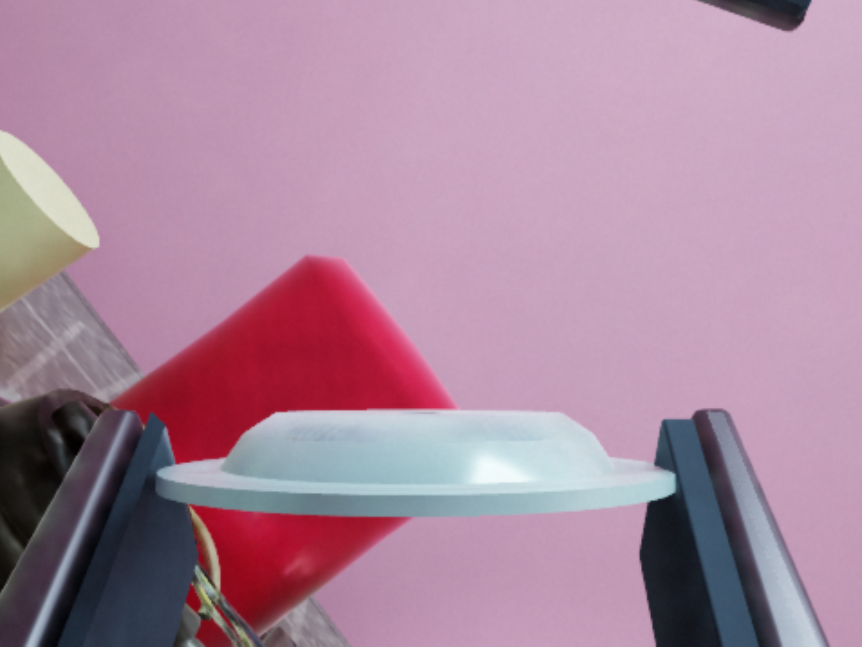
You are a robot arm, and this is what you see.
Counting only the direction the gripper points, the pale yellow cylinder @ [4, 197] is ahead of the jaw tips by 32.2 cm.
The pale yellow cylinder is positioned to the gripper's left.
